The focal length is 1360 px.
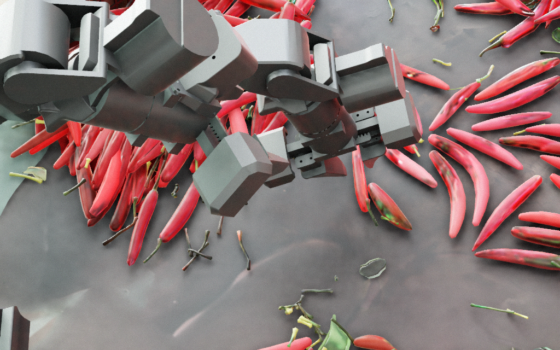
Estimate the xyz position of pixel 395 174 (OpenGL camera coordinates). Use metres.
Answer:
(0.137, 0.000, -1.618)

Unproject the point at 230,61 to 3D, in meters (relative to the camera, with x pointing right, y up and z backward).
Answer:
(-0.039, 0.088, -1.059)

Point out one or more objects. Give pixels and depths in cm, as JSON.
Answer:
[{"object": "loose chili", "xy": [359, 182], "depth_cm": 159.7}]

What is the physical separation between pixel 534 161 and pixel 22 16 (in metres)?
0.80

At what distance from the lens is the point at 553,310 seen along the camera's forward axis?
1.49 metres

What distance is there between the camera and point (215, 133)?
110.0 centimetres

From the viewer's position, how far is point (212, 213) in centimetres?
108.4

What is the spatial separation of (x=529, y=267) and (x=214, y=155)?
1.865 feet

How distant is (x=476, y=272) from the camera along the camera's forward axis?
1527mm

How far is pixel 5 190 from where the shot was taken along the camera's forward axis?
1650 millimetres

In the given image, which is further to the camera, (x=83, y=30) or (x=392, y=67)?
(x=392, y=67)

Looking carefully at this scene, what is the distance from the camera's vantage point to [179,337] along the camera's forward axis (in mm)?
1508

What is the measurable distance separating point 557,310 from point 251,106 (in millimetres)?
456

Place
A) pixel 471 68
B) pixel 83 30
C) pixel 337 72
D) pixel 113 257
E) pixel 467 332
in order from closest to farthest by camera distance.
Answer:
pixel 83 30 < pixel 337 72 < pixel 467 332 < pixel 113 257 < pixel 471 68

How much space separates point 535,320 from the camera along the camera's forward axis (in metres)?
1.48

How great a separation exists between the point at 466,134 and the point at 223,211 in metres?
0.61

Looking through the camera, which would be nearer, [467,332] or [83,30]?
[83,30]

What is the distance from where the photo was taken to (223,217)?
1.60 m
